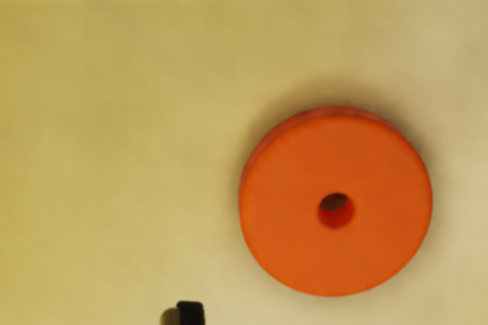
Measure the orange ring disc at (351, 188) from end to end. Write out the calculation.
Real span: about 3.6 cm
Edge pixels: (253, 255), (414, 147)
Span in the image = sqrt((414 - 253)^2 + (255 - 147)^2) = 194 px
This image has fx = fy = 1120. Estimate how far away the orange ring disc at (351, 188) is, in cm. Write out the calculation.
Depth = focal length * real span / span in the image = 1120 * 3.6 / 194 = 20.8 cm
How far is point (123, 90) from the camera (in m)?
0.21
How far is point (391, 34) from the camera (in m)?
0.21
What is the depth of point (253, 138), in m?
0.22
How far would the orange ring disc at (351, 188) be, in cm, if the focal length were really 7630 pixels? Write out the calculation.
Depth = focal length * real span / span in the image = 7630 * 3.6 / 194 = 141.6 cm
